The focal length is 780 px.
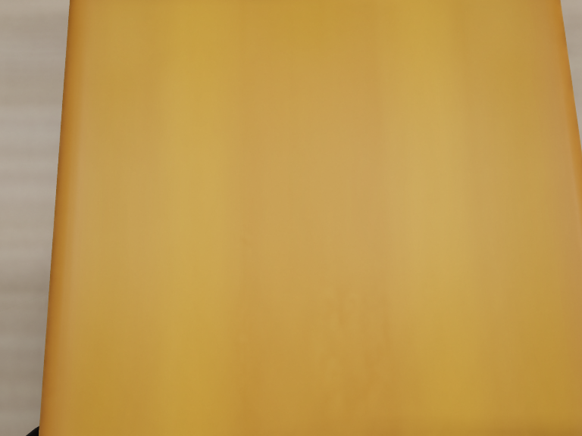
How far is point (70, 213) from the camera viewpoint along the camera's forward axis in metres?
0.100

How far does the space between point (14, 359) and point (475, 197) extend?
0.140m

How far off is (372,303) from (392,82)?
0.098ft

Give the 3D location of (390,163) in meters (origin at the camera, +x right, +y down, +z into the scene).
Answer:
(0.013, -0.007, 0.100)

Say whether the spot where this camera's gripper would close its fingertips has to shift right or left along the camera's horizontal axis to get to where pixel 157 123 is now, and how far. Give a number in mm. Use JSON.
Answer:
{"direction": "left", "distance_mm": 22}

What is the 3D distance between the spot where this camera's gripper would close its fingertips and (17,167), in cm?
13.6

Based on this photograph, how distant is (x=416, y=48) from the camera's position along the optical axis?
10.5 cm

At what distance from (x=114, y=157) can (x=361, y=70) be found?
0.114 feet

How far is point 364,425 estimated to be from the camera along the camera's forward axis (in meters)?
0.091

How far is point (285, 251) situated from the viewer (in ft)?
0.320

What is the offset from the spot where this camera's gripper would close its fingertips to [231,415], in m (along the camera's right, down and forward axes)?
(-0.011, -0.009, -0.016)

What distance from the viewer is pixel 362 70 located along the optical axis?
104 mm

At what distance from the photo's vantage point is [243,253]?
0.098 metres

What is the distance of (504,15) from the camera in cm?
10.6

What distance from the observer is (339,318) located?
0.311 feet

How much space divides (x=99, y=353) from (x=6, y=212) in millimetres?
125

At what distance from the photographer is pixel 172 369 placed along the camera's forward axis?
9.4 cm

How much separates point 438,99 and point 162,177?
3.7 centimetres

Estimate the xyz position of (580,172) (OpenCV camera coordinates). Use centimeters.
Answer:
(3.7, -0.6, 10.0)

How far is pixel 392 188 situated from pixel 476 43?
0.024 metres

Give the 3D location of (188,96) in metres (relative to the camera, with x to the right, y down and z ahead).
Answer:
(-0.014, -0.016, 0.104)
